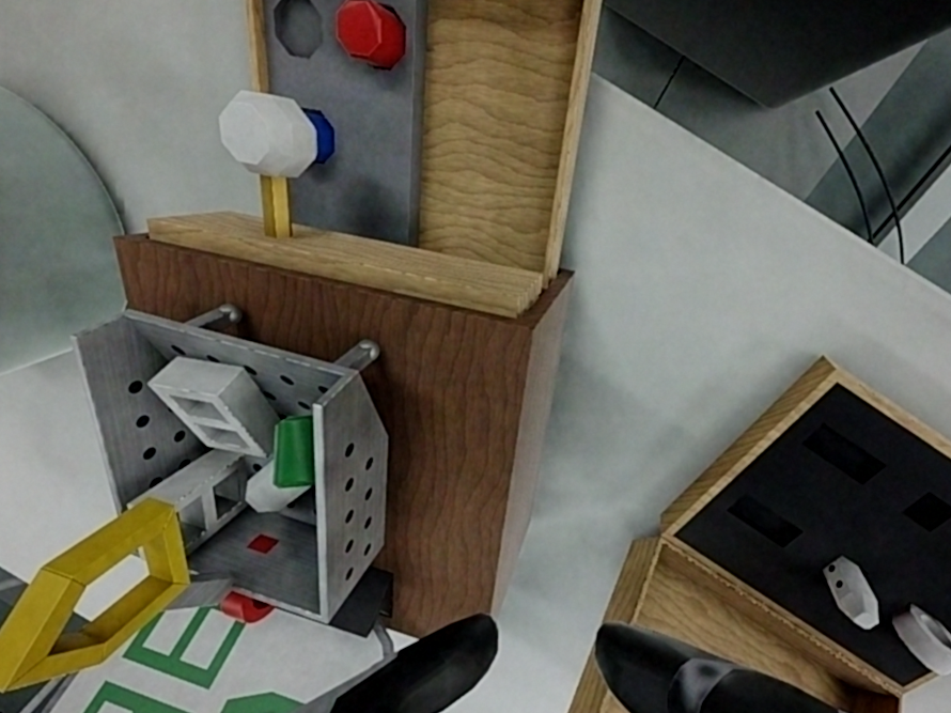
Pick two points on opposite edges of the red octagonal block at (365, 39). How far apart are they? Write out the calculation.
Real size: about 2.1 cm
Edge pixels: (355, 58), (385, 8)
Apparent size = sqrt((385 - 355)^2 + (58 - 8)^2) = 58 px
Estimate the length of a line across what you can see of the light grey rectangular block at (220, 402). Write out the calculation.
Real size: about 3.9 cm
Edge pixels: (177, 357), (271, 454)
Apparent size = sqrt((271 - 177)^2 + (454 - 357)^2) = 135 px
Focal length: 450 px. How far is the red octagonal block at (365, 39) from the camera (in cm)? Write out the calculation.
Depth = focal length * real size / apparent size = 450 * 2.1 / 58 = 16.3 cm
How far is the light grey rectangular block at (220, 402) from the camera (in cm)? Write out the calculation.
Depth = focal length * real size / apparent size = 450 * 3.9 / 135 = 13.0 cm
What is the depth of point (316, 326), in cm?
14.7
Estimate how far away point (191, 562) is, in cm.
14.4
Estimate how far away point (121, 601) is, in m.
0.110
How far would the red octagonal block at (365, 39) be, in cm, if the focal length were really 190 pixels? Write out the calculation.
Depth = focal length * real size / apparent size = 190 * 2.1 / 58 = 6.9 cm
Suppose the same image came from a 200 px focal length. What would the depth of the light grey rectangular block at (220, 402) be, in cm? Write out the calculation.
Depth = focal length * real size / apparent size = 200 * 3.9 / 135 = 5.8 cm
